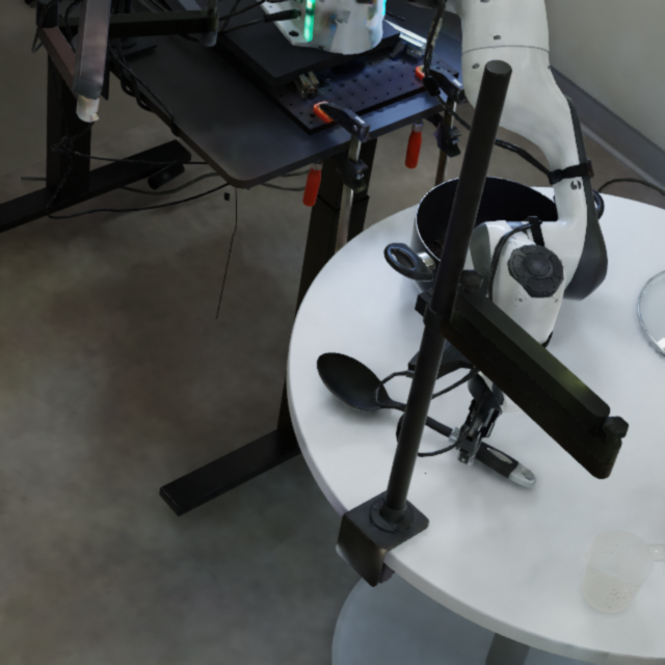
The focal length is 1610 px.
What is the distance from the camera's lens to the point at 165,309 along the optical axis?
11.006ft

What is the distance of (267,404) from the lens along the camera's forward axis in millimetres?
3198

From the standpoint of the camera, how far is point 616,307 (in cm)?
243.6

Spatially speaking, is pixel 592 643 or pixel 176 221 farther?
pixel 176 221

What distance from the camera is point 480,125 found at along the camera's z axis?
63.69 inches

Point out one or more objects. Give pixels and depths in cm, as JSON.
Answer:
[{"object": "dark ladle", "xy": [346, 387], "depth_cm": 223.1}, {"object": "clear plastic measuring cup", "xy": [627, 572], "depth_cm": 204.9}]

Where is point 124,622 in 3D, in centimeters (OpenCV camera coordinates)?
(-36.1, 50.4, 278.6)

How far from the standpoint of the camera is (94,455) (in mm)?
3046

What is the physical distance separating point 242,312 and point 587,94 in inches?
44.64

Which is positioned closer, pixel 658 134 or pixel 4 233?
pixel 4 233

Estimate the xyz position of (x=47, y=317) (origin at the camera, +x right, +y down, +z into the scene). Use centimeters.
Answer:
(-58.5, -3.1, 329.2)

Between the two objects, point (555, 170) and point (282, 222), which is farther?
point (282, 222)

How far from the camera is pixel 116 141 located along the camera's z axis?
12.237 feet

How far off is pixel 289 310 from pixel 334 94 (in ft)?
3.25

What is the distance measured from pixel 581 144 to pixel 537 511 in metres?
0.49

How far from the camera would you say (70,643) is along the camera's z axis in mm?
2741

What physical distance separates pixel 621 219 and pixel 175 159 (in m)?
1.33

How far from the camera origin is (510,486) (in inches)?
84.64
